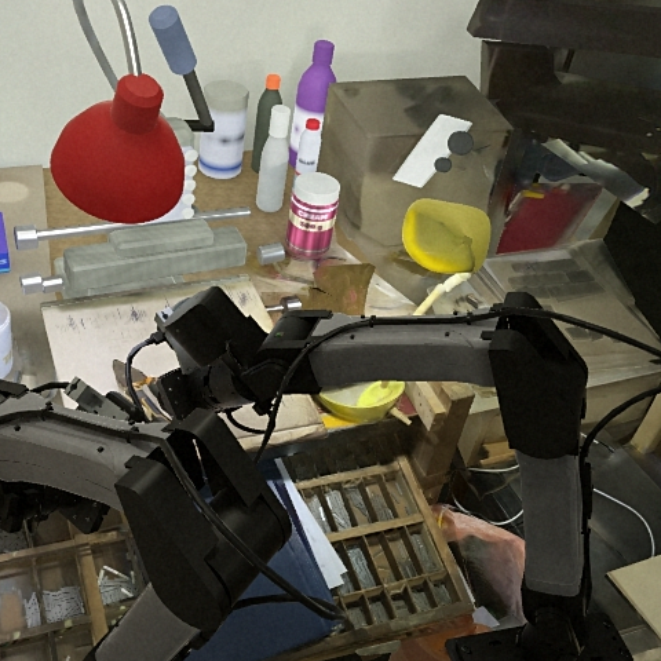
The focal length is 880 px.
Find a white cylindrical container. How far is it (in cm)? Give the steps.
Location: (222, 101)
Edges: (219, 179), (227, 80)
Size in pixels = sqrt((227 - 219)^2 + (179 - 80)^2) = 99 px
True size: about 19.2 cm
Depth = focal length * true size / size in pixels = 880 * 19.2 / 99 = 170.7 cm
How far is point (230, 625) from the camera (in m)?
1.25
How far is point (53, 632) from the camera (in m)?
1.20
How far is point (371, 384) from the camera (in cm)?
141.5
